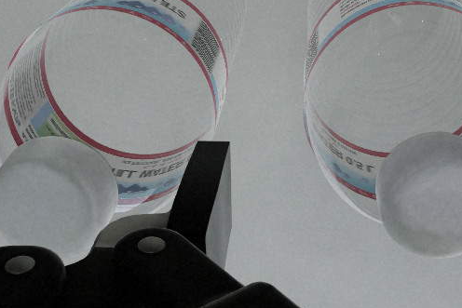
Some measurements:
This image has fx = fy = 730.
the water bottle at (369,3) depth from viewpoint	8 in
